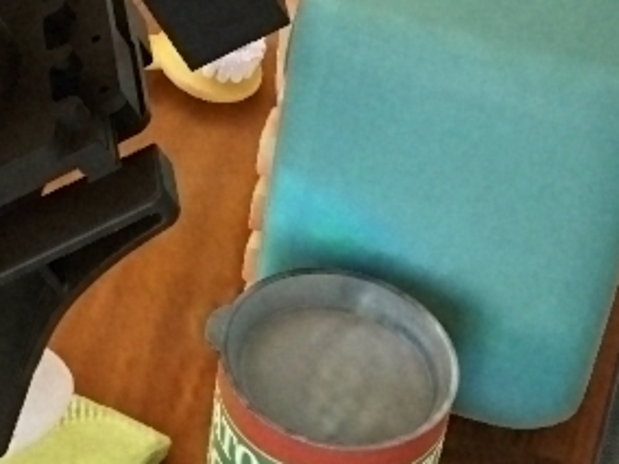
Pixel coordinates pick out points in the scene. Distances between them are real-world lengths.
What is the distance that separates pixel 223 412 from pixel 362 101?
3.78 inches

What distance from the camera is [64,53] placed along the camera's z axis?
504 mm

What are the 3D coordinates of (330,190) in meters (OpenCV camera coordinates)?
(0.006, -0.012, 0.611)

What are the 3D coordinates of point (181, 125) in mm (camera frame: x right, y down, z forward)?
(-47, -39, 777)

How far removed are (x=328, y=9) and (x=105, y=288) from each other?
16.7 cm

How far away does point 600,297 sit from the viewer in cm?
62.0

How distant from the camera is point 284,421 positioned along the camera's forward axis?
22.61 inches

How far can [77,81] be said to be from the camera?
504 mm

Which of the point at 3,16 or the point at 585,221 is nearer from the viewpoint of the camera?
the point at 3,16

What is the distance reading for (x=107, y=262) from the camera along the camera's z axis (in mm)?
506

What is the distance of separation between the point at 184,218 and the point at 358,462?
0.20 metres

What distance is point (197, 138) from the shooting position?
0.77 meters

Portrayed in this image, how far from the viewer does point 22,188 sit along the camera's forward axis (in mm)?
492

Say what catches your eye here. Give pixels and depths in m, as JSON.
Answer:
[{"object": "tomato sauce can", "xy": [293, 425], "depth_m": 0.574}]

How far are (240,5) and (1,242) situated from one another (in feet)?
0.31

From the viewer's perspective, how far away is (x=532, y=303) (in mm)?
617

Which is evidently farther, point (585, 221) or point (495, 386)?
point (495, 386)

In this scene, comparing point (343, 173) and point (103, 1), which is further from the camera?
point (343, 173)
